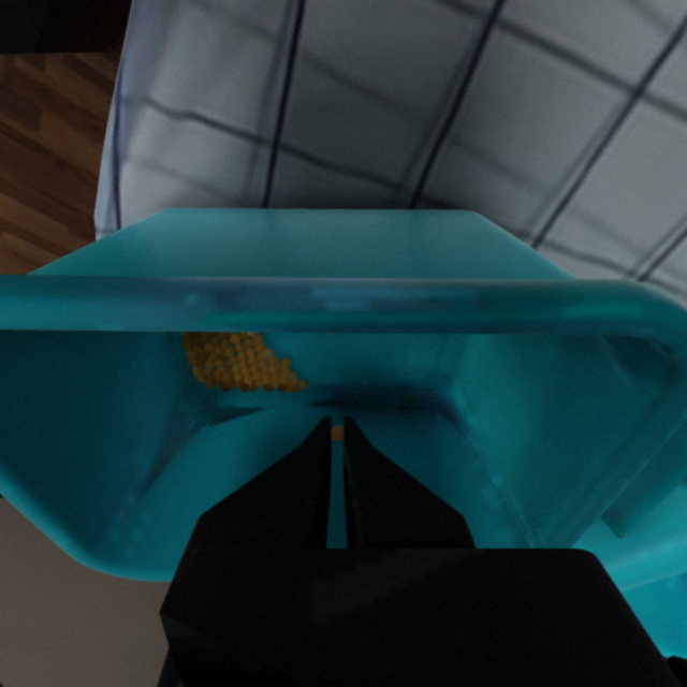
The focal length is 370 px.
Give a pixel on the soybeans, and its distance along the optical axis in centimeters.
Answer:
(219,376), 21.6 centimeters

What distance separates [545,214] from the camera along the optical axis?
0.163m

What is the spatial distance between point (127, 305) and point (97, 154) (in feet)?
3.361

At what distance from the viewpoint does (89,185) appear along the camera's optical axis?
0.888m

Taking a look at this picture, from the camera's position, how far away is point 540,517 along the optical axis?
141 mm

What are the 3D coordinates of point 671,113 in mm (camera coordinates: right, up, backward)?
(123, 86, -139)

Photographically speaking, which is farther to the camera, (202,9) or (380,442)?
(380,442)

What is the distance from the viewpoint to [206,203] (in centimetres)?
16.2

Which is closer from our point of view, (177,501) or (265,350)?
(177,501)

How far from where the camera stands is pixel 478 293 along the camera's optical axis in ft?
0.239

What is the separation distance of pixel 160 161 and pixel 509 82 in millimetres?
137

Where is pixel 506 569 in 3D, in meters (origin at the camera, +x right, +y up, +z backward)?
(0.026, -0.036, -0.059)

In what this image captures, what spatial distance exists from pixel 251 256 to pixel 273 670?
9.3 cm

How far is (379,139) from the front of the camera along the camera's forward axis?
14.5cm

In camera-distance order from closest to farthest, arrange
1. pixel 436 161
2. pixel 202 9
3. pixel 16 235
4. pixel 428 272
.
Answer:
pixel 428 272
pixel 202 9
pixel 436 161
pixel 16 235

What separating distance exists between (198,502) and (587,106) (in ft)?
0.766

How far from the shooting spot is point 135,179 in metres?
0.156

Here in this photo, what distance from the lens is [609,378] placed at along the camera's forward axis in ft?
0.341
